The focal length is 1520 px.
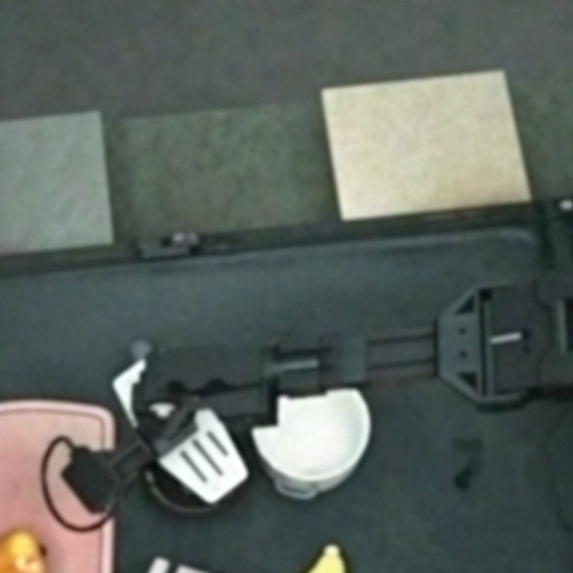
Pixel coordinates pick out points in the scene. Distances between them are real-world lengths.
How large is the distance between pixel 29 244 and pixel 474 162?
1.710 ft

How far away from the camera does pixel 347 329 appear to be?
5.185 ft

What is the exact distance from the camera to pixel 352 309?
159.0 centimetres

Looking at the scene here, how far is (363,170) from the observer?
5.821 feet

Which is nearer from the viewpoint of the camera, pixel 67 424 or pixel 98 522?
pixel 98 522

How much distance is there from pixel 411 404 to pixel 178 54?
4.006 ft

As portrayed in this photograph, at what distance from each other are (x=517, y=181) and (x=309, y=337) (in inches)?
23.82

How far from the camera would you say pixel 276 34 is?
2.633 metres

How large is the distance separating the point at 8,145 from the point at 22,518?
492 millimetres

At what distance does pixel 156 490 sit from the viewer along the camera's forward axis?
4.843 feet

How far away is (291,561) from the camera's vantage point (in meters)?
1.476

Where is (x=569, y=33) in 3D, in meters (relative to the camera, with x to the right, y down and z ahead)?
(0.493, -0.440, 2.654)

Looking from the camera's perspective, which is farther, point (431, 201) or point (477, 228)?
point (431, 201)

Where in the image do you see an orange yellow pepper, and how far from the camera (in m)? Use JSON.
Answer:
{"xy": [9, 554], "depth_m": 1.422}

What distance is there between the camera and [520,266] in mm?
1617

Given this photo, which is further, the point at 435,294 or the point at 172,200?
the point at 172,200

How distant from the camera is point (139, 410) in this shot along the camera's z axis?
1.317 m

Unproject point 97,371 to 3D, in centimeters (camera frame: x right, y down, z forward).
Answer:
(-19.2, 8.7, 155.2)
